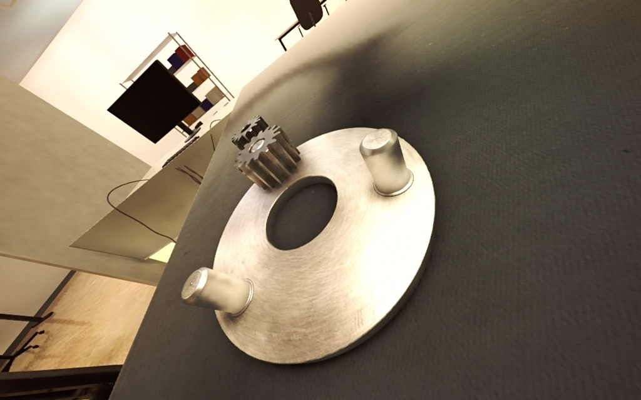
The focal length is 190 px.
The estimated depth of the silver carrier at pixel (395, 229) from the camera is 72 millimetres.
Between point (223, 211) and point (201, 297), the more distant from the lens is point (223, 211).
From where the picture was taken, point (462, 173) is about 80 millimetres away.
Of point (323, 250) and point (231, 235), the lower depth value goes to point (323, 250).
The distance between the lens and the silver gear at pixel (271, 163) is 128 millimetres.
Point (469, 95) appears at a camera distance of 103 millimetres.
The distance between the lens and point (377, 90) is 159 millimetres.
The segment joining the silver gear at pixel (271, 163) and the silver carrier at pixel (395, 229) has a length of 92 millimetres.
